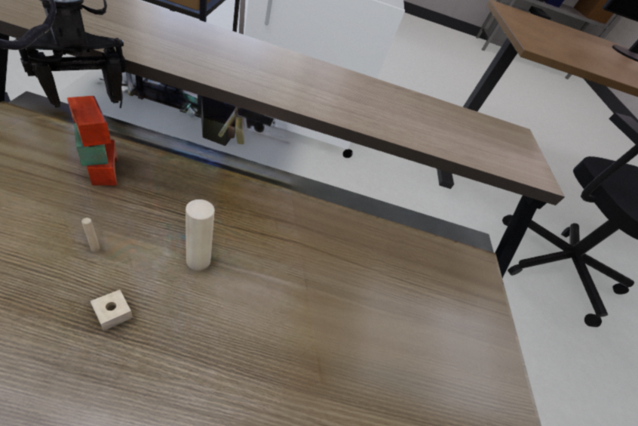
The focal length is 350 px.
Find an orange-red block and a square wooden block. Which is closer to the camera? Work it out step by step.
Orange-red block: pixel (84, 110), depth ≈ 41.6 cm
Square wooden block: pixel (108, 320), depth ≈ 34.1 cm
Compare the depths: 34.1 < 41.6
Closer: square wooden block
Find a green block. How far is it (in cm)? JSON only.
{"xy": [99, 158], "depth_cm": 44.0}
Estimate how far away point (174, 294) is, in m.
0.391
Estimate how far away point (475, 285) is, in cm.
50.8
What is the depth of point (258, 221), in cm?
48.9
